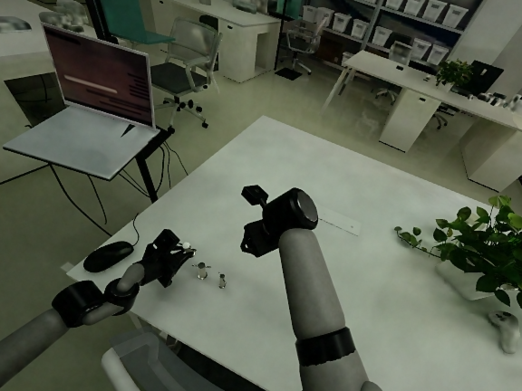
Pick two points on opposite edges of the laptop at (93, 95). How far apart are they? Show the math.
True size: about 39.7 cm
Edges: (71, 170), (110, 42)
Size in the image = sqrt((110 - 71)^2 + (170 - 42)^2) = 134 px
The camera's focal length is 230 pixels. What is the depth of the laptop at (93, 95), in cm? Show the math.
Distance = focal length * true size / size in the image = 230 * 39.7 / 134 = 68.1 cm
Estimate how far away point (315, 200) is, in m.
1.011
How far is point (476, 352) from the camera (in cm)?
69.6
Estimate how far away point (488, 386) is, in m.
0.639
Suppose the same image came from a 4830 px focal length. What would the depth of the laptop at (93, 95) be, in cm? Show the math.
Distance = focal length * true size / size in the image = 4830 * 39.7 / 134 = 1431.0 cm
